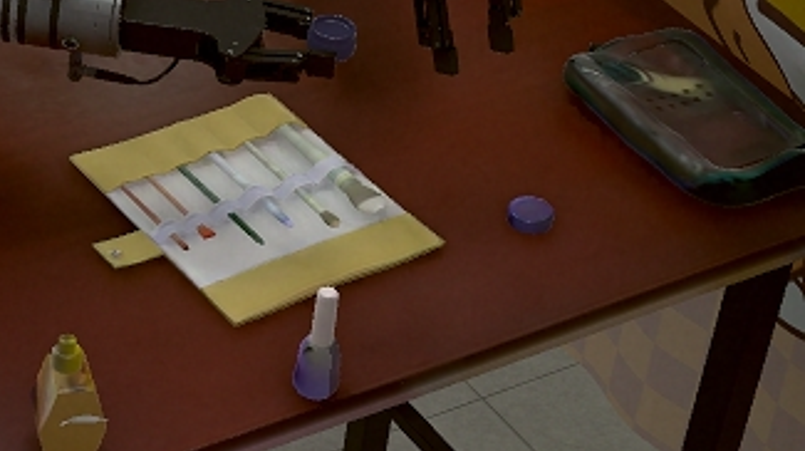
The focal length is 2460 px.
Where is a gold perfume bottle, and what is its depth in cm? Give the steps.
Pixel: (53, 390)
Edges: (34, 420), (98, 402)
Span in the image = √((98 − 34)² + (420 − 402)²) = 66 px
Physical span ≈ 4.6 cm
Distance from the camera = focal length × physical span / span in the image = 2460 × 4.6 / 66 = 171.5 cm
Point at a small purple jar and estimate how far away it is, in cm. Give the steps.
Pixel: (323, 38)
Edges: (307, 38), (356, 38)
Span in the image = 356 − 307 = 49 px
Physical span ≈ 3.4 cm
Distance from the camera = focal length × physical span / span in the image = 2460 × 3.4 / 49 = 170.7 cm
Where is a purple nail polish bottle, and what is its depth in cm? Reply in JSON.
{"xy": [310, 370], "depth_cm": 168.0}
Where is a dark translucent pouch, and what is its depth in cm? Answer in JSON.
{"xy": [640, 68], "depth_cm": 200.1}
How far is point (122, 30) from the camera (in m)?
1.71
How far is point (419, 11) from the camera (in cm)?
172.0
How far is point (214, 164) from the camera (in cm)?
189.6
